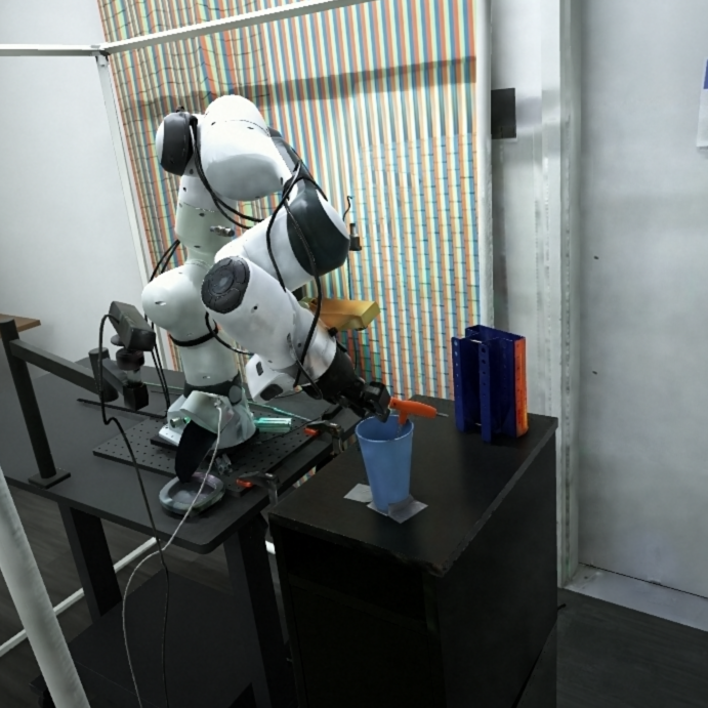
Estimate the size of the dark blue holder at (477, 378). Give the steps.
Real span ≈ 21.4 cm
Edges: (487, 326), (491, 440)
Apparent span = √((491 - 487)² + (440 - 326)²) = 114 px
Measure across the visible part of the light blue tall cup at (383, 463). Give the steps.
Real span ≈ 7.1 cm
Edges: (364, 463), (410, 463)
Apparent span = 410 - 364 = 46 px
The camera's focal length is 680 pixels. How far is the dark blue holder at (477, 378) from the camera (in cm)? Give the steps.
Distance = focal length · real span / apparent span = 680 · 21.4 / 114 = 127.6 cm
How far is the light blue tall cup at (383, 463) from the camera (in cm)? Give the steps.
Distance = focal length · real span / apparent span = 680 · 7.1 / 46 = 105.0 cm
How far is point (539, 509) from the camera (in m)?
1.304
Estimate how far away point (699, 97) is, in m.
1.713
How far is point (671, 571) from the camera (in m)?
2.173
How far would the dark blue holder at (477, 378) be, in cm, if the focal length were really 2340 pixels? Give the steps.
Distance = focal length · real span / apparent span = 2340 · 21.4 / 114 = 439.3 cm
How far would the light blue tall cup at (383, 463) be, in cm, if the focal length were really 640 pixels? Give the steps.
Distance = focal length · real span / apparent span = 640 · 7.1 / 46 = 98.8 cm
